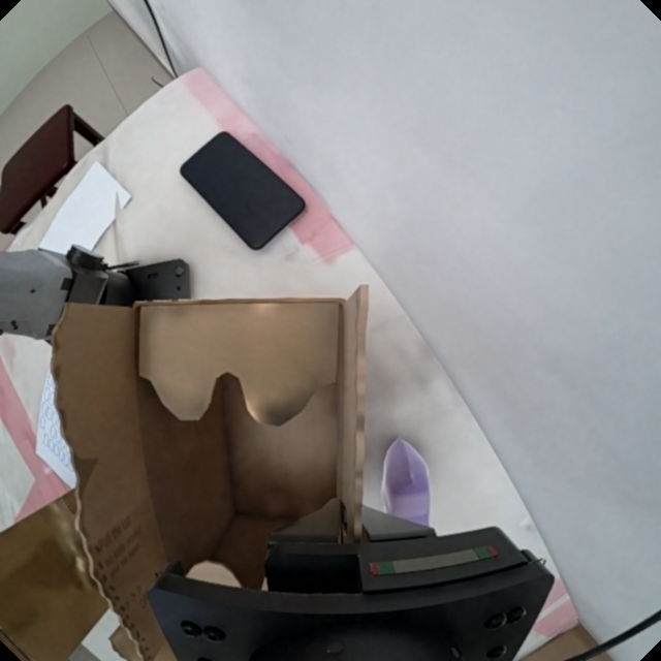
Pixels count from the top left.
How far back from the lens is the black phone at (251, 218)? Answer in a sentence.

The camera is separated from the black phone at (251, 218) by 0.321 m.

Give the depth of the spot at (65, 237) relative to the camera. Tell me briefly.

The spot at (65, 237) sits 0.329 m from the camera.

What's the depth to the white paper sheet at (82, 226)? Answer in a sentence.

From where the picture was taken, the white paper sheet at (82, 226) is about 0.329 m away.

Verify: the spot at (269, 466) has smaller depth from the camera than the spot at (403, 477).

nope

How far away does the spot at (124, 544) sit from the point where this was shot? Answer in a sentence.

The distance from the camera to the spot at (124, 544) is 0.101 m.

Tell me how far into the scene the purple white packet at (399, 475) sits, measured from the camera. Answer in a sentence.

The purple white packet at (399, 475) has a depth from the camera of 0.240 m.

